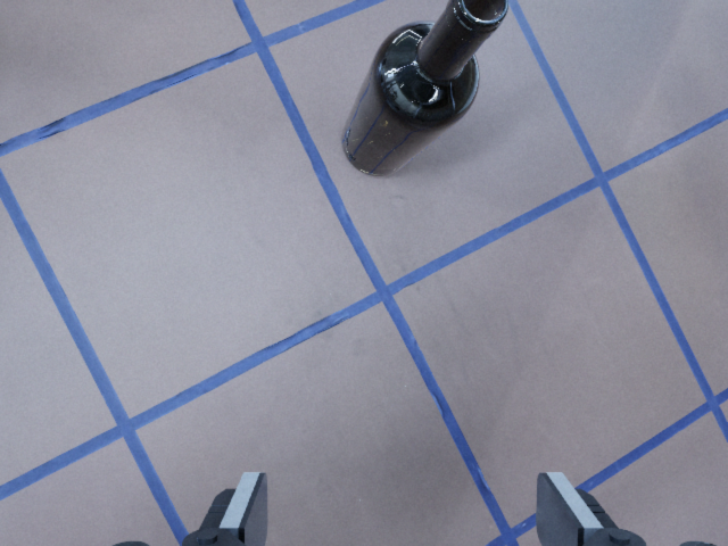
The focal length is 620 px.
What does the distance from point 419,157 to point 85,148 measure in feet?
0.92

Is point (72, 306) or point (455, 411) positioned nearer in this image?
point (72, 306)

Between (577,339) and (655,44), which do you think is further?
(655,44)

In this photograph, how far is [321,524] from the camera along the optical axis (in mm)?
520

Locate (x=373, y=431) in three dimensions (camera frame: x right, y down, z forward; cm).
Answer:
(0.8, 13.6, 53.5)

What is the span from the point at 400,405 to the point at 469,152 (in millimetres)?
237

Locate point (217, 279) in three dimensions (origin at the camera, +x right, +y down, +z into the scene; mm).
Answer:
(-122, 5, 520)

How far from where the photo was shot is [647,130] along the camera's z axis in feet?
2.00

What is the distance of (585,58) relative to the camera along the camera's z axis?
1.981ft

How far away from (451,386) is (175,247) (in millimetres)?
265

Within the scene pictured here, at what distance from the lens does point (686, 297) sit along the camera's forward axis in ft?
1.99

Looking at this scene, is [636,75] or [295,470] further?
[636,75]

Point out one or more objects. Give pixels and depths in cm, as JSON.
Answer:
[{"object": "black wine bottle", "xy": [438, 68], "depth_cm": 36.4}]

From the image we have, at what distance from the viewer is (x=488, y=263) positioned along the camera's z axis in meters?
0.57

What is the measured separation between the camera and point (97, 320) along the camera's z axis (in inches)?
19.63

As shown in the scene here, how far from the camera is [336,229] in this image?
54.3 centimetres

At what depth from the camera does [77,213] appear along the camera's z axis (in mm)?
502
